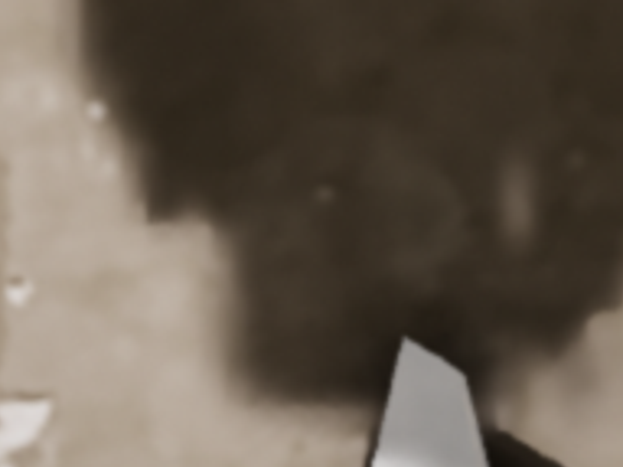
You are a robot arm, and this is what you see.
<question>Depth reading at the surface at column 510, row 455? Use millimetres. Leave out the unit.</question>
<answer>220</answer>
<question>What distance separates the surface at column 79, row 351 from the camera? Use millimetres. Leave out the unit.</question>
<answer>221</answer>
<question>How far from the camera would you say the surface at column 210, row 259 is? Use millimetres. Leave out the unit.</question>
<answer>214</answer>
<question>The surface at column 314, row 76 — depth? Use millimetres. Leave out the unit.</question>
<answer>202</answer>
